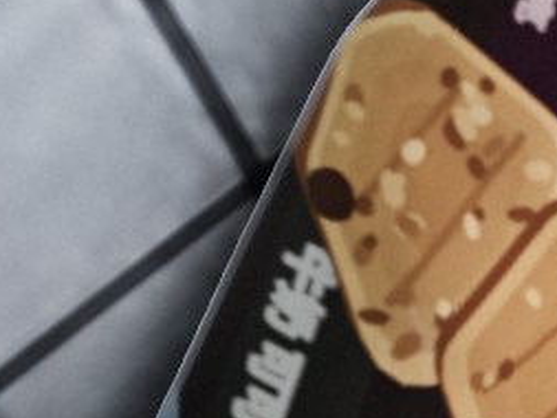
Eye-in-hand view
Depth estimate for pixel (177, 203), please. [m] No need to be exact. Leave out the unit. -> 0.16
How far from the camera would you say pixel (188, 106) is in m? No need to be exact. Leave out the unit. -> 0.16
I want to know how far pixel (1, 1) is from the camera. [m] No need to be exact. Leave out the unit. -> 0.15
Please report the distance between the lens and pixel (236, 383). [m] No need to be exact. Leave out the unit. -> 0.15
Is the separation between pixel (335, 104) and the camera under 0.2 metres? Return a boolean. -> True
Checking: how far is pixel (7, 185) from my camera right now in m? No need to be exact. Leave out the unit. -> 0.15
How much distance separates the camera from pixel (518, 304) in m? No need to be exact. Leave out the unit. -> 0.14
